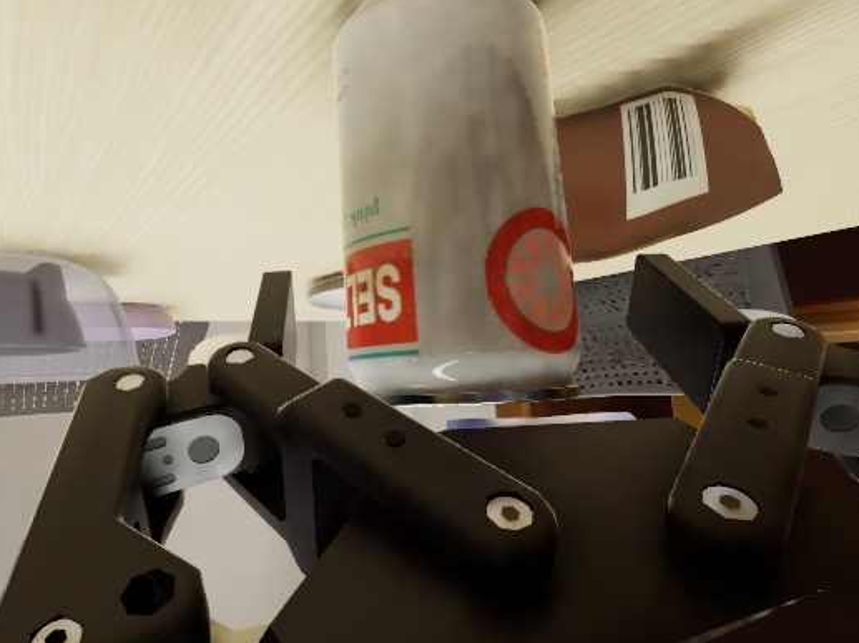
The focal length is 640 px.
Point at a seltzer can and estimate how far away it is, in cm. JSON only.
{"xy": [477, 53], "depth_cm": 14.6}
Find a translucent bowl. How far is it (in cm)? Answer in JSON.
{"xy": [10, 329], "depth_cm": 39.0}
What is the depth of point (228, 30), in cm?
18.0
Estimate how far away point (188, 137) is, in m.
0.255
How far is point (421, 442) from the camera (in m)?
0.085
